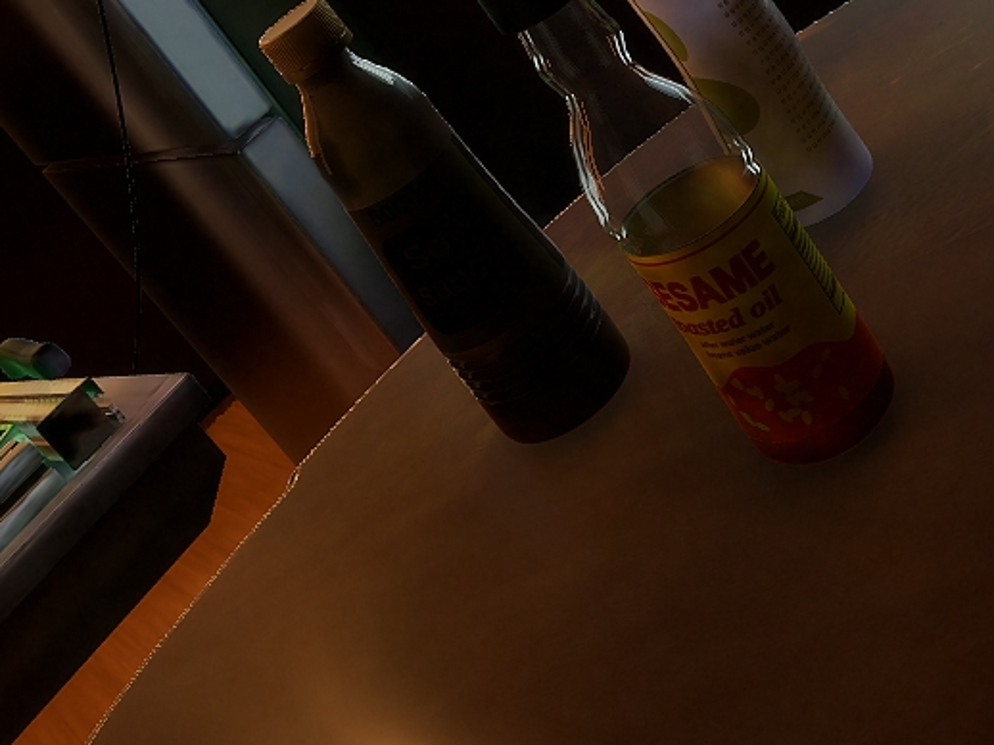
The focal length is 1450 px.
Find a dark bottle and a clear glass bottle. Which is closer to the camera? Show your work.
Dark bottle: at (478, 258), depth: about 58.9 cm
Clear glass bottle: at (686, 160), depth: about 45.8 cm
Depths: 45.8 < 58.9
Closer: clear glass bottle
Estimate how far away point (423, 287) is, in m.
0.60
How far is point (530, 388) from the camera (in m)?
0.61
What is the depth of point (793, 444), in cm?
49.7
